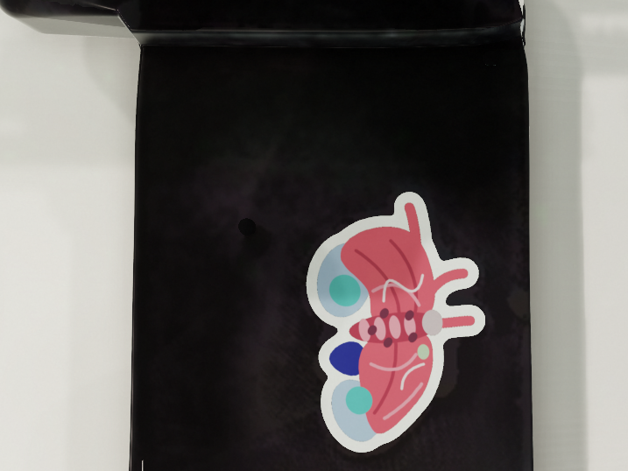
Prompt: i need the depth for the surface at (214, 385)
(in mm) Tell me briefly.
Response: About 162 mm.

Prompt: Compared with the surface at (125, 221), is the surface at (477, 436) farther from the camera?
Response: No.

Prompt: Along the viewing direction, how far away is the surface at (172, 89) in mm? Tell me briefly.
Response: Roughly 169 mm.

